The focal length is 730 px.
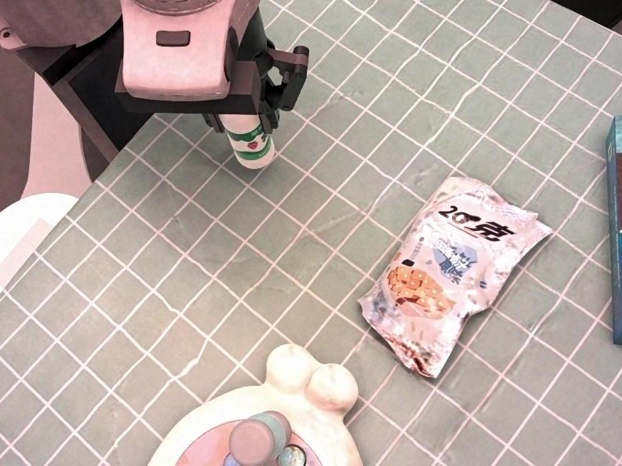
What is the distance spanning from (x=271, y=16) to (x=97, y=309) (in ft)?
1.225

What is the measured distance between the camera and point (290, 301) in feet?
2.267

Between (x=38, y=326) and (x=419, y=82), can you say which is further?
(x=419, y=82)

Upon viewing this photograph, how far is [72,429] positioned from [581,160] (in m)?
0.547

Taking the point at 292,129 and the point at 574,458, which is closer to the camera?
the point at 574,458

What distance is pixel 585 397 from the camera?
0.631m

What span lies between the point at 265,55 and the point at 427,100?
26.7 centimetres

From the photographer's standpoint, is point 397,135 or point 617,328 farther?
point 397,135

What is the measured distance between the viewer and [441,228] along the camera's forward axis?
2.217 feet

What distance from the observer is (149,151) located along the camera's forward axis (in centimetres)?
76.8

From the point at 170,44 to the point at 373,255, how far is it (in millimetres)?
327

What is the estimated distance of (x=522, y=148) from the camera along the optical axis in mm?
724

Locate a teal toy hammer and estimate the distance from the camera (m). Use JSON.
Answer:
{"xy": [254, 444], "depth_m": 0.527}

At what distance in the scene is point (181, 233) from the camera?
73.1 cm

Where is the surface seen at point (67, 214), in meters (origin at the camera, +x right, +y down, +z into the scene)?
(-0.253, -0.019, 0.757)

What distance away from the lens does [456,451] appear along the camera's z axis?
62.6cm

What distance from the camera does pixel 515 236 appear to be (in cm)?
67.2

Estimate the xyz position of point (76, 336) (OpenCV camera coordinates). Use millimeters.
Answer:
(-227, 100, 702)
